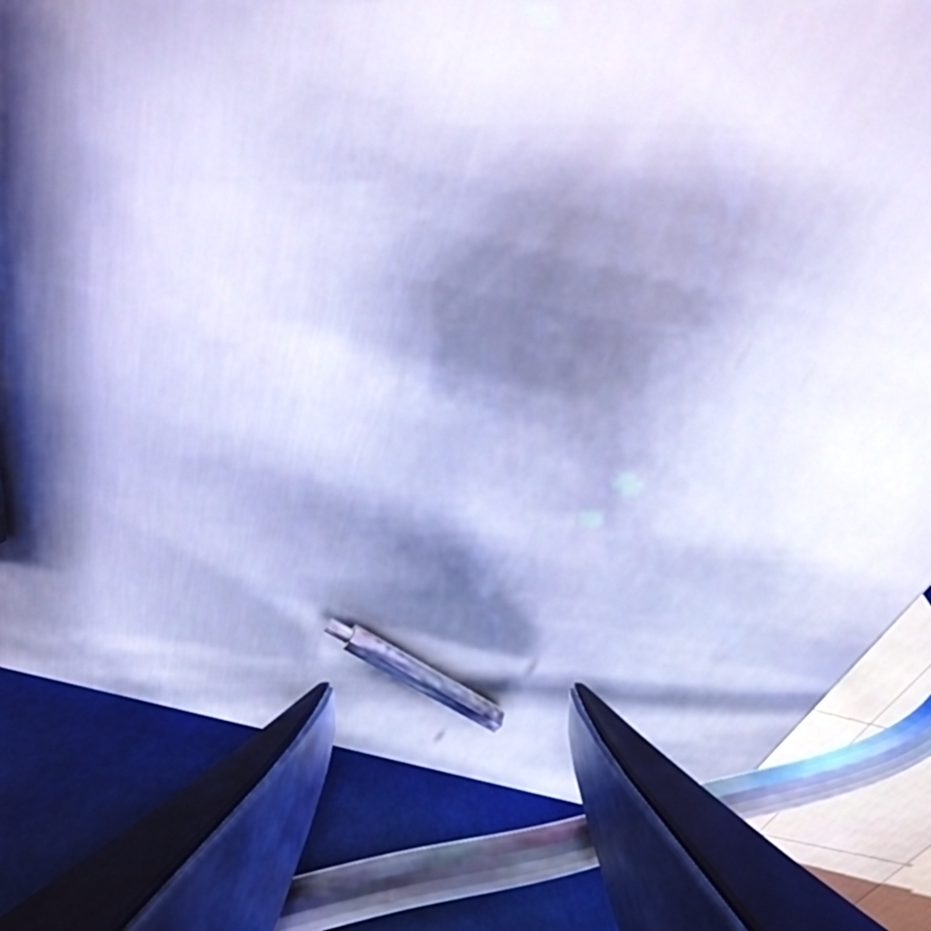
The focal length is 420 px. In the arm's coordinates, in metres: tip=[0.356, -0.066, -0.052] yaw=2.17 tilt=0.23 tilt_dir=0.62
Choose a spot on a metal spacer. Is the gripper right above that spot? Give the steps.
Metal spacer: pixel (439, 692)
Where the gripper would land: (448, 664)
Offset right in the image ≈ -0.002 m
Offset up in the image ≈ -0.002 m
Image right, in the arm's axes = (cos(yaw), sin(yaw)) = (cos(2.17), sin(2.17)) = (-0.564, 0.826)
Image up, in the arm's axes = (-sin(yaw), cos(yaw)) = (-0.826, -0.564)
Move = offset right * image right + offset up * image up = -0.002 * (-0.564, 0.826) + (-0.002) * (-0.826, -0.564) = (0.003, -0.001) m
Target = tip + move = (0.356, -0.066) + (0.003, -0.001) = (0.359, -0.067) m
Length of the move = sqrt(0.003^2 + (-0.001)^2) = 0.003 m
Lined up (within 0.02 m)? 0.003 < 0.02, so yes
